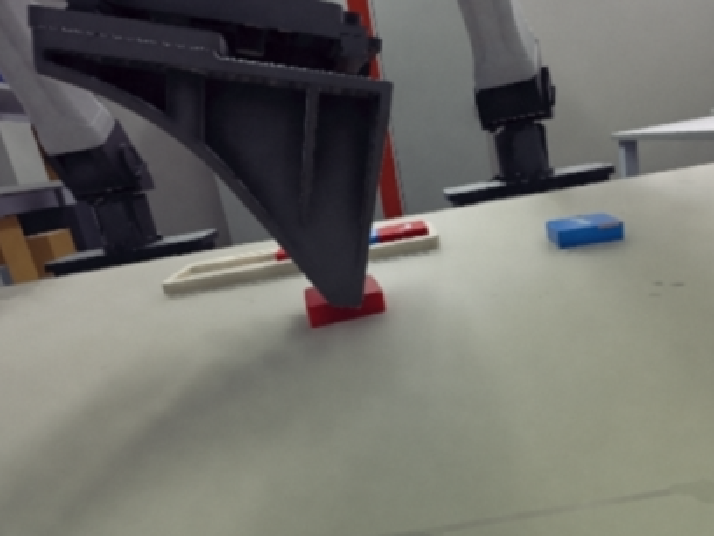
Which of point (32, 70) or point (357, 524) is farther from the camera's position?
point (32, 70)

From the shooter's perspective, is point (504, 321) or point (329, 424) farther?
point (504, 321)

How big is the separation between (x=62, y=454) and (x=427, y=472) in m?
0.105

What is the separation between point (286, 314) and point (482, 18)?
39.1 centimetres

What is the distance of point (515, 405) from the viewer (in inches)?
4.86

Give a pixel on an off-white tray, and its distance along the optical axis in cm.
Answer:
[252,268], 31.6 cm

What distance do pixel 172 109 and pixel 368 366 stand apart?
0.098 meters

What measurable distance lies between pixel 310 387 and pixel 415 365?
0.107ft

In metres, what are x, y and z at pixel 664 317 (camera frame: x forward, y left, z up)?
(0.155, -0.096, -0.016)

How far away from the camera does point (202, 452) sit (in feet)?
0.433

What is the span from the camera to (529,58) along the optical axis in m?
0.525

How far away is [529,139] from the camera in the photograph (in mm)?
594

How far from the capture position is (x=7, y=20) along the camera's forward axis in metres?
0.495

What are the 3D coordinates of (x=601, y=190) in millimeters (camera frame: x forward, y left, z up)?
(412, -200, 64)

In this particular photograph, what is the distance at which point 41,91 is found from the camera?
54.1cm

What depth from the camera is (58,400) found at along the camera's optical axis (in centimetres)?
18.8

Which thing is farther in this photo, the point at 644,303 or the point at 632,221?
the point at 632,221

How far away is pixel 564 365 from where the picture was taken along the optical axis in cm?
13.8
